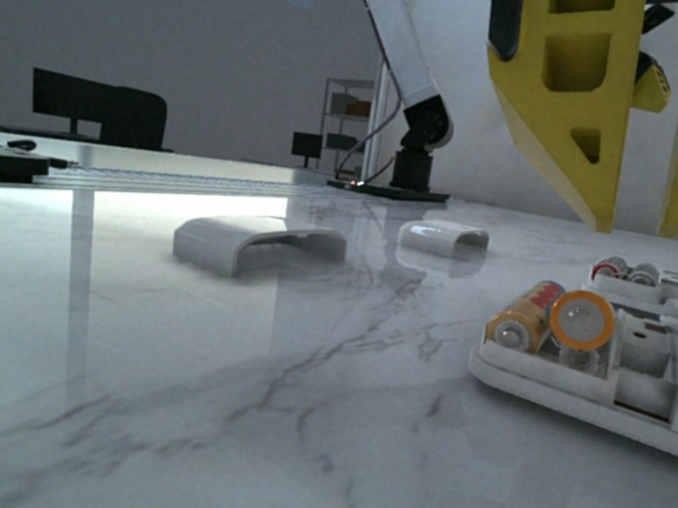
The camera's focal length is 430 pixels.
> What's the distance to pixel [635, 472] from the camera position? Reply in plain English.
Estimated at 6.1 centimetres.
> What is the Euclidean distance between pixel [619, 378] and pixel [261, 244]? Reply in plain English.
Somewhere around 14.4 centimetres.
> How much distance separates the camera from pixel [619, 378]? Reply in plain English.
About 6.8 centimetres.
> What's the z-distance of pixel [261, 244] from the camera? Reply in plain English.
About 18.6 centimetres from the camera.
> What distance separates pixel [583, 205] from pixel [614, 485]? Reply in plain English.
It's about 4.6 centimetres.
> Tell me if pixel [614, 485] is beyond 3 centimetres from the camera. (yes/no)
Yes
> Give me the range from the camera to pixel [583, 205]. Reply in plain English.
7.6 centimetres from the camera.
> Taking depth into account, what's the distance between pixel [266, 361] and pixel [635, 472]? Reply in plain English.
~6.4 centimetres
